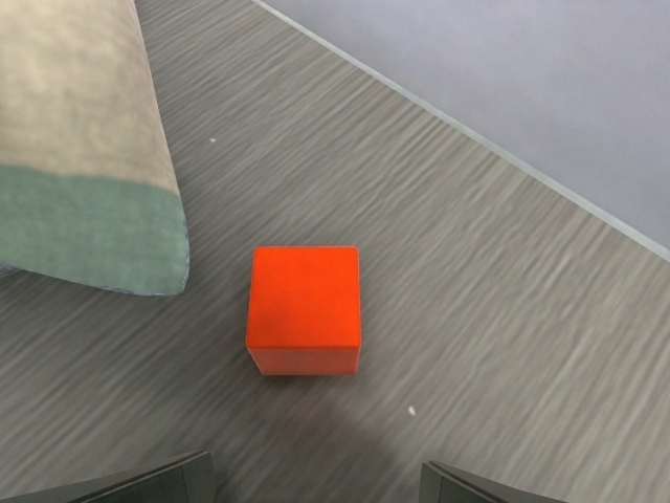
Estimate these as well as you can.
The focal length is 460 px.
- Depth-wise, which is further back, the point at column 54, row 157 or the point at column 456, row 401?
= point at column 456, row 401
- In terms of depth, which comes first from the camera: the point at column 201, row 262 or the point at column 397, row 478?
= point at column 397, row 478
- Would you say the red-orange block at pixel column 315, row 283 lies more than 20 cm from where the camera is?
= no
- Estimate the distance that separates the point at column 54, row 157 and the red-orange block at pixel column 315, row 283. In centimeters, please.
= 6.1
